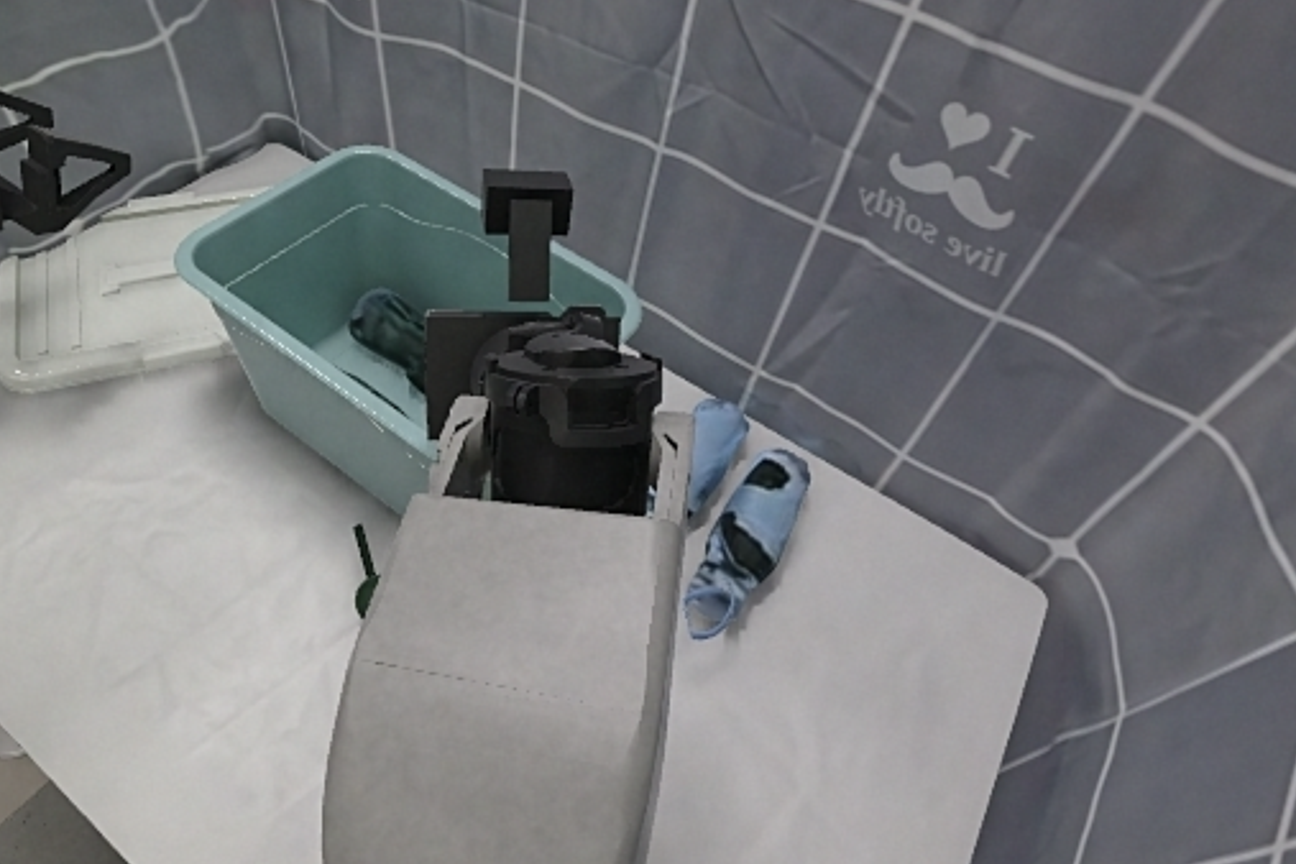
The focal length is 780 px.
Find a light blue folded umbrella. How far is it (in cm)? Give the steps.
Position in the image: (763, 492)
Opposite edges: (711, 529), (776, 562)
Apparent span = sqrt((776 - 711)**2 + (562 - 529)**2) = 73 px
Actual span ~ 5.9 cm
Depth = focal length * actual span / apparent span = 780 * 5.9 / 73 = 63.0 cm
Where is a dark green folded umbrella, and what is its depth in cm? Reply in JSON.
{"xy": [389, 341], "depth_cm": 73.3}
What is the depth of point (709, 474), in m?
0.674
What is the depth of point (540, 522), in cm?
24.4
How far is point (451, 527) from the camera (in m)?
0.247
